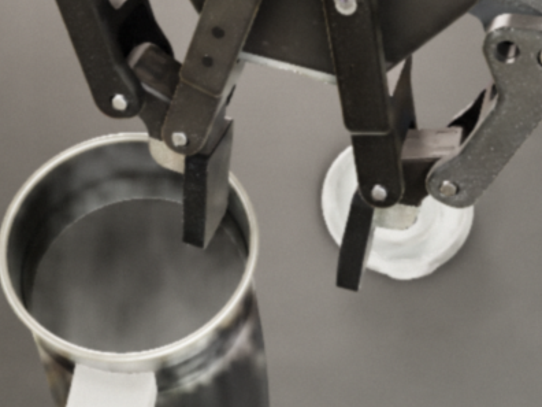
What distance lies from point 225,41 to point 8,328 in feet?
1.158

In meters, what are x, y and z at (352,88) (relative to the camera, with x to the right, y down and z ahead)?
(0.020, -0.028, 0.240)

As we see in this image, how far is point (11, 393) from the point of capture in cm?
53.3

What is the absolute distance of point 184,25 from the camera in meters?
0.662

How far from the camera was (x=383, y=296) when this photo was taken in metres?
0.563

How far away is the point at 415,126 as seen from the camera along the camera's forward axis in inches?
10.78

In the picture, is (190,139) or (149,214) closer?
(190,139)

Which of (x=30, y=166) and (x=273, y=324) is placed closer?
(x=273, y=324)

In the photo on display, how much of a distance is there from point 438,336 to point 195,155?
30.9cm

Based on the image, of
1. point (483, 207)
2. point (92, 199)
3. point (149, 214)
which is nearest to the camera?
point (92, 199)

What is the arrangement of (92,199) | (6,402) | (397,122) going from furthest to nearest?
(6,402) > (92,199) > (397,122)

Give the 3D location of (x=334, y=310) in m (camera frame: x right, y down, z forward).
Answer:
(0.036, 0.061, 0.559)

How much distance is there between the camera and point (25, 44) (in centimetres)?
65.2

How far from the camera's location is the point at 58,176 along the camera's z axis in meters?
0.339

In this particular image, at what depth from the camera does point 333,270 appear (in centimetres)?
57.2

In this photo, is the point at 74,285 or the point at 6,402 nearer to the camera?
the point at 74,285

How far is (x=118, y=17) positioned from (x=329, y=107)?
376mm

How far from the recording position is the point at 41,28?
65.9 cm

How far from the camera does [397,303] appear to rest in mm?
561

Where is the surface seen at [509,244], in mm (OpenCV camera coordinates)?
(143, 25, 582)

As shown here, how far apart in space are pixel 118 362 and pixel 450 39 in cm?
42.9

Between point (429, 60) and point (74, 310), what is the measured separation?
32.8 centimetres

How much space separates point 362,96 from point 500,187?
1.250 ft
